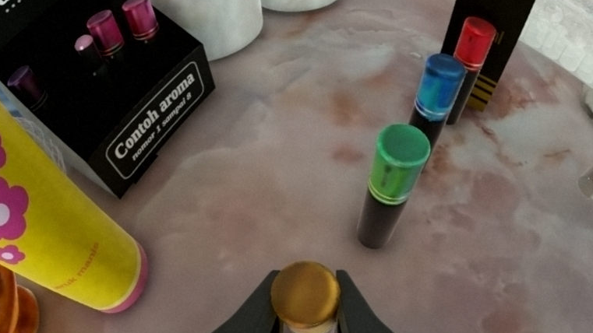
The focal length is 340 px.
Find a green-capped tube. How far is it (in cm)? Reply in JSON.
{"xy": [388, 189], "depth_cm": 12.3}
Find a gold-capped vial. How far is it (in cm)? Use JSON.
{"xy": [306, 317], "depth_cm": 8.4}
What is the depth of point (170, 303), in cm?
16.1
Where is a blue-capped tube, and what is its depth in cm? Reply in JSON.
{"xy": [445, 67], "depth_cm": 13.3}
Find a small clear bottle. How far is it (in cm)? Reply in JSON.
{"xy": [591, 183], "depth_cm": 18.4}
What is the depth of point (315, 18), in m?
0.284
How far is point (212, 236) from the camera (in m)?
0.180
